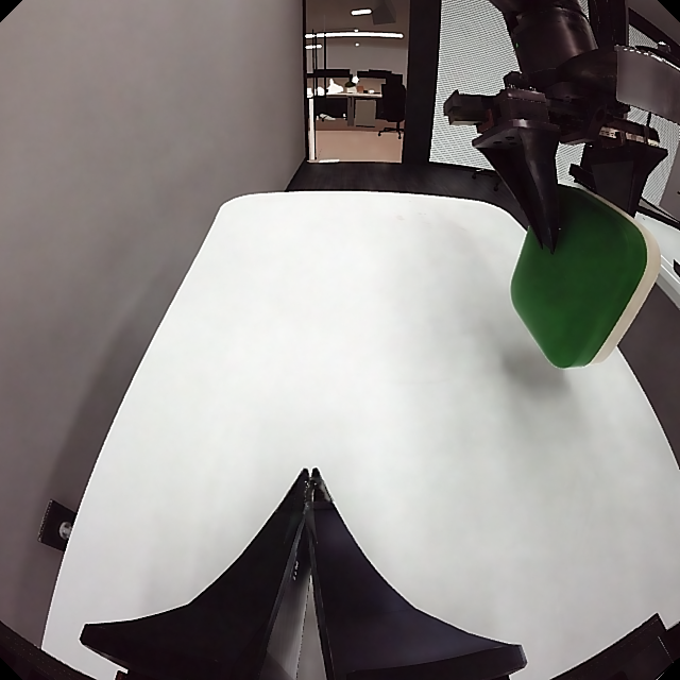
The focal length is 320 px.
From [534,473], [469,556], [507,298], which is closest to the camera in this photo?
[469,556]

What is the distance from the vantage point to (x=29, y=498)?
0.965 ft

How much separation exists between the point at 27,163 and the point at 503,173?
2.030ft

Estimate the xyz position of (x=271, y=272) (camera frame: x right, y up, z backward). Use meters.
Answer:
(-0.068, 0.067, -0.307)

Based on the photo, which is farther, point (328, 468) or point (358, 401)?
point (358, 401)

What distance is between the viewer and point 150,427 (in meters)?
0.182

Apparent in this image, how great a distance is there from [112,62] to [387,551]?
2.869 feet

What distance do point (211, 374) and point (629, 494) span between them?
312 millimetres

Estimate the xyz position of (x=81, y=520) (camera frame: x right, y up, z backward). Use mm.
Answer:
(-160, -111, -130)

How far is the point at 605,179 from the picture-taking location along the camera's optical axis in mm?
143

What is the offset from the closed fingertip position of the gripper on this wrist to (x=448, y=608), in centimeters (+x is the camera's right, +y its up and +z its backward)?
(6.2, -8.4, -0.9)

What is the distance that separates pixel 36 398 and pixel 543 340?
0.653 m

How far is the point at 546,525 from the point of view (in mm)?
136

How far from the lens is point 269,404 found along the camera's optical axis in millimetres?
200

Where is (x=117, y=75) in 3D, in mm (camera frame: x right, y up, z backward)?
(-473, 561, -395)

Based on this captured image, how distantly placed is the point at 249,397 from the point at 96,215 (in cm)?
57.5

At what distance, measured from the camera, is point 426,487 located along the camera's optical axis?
0.527ft

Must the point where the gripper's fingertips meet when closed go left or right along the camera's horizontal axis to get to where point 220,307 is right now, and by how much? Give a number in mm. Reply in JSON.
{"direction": "left", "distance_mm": 96}

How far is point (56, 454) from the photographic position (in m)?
0.381

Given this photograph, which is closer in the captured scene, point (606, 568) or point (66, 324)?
point (606, 568)

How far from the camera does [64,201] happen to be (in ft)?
1.235

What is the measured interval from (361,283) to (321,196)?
24.5cm

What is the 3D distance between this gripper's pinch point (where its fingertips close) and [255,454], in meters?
0.085

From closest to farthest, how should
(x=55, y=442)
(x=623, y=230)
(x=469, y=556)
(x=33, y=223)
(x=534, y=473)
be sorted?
(x=623, y=230) → (x=469, y=556) → (x=534, y=473) → (x=33, y=223) → (x=55, y=442)

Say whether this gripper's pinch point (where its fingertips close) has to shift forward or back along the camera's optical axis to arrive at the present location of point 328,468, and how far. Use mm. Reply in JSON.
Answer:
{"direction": "forward", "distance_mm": 68}

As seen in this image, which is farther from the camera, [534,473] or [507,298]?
[507,298]

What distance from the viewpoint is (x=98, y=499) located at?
142 millimetres
